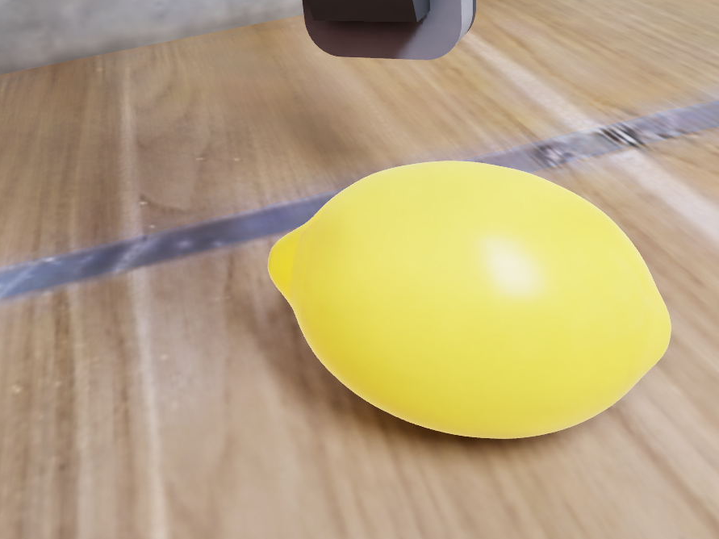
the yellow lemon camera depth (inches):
6
